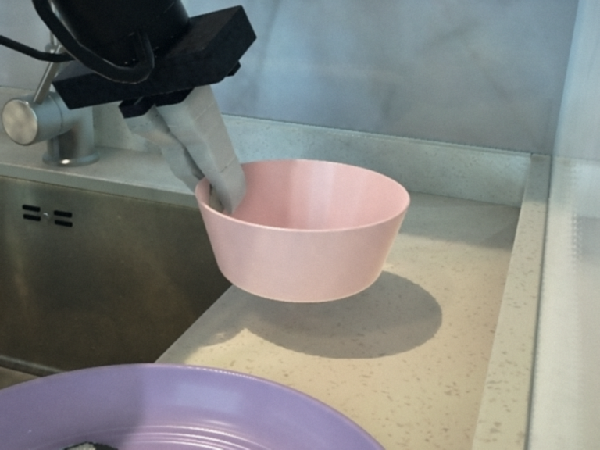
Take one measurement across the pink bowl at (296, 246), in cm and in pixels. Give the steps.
True span ≈ 9.9 cm
Edges: (207, 230), (398, 230)
Span in the image = 398 - 207 = 191 px
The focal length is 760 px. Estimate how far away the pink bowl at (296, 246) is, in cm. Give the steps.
Depth = focal length · true span / span in the image = 760 · 9.9 / 191 = 39.4 cm
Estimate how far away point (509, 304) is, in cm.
36.8
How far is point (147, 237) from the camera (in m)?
0.663
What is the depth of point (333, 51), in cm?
66.0
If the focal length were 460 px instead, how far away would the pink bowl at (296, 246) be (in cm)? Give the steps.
Depth = focal length · true span / span in the image = 460 · 9.9 / 191 = 23.8 cm
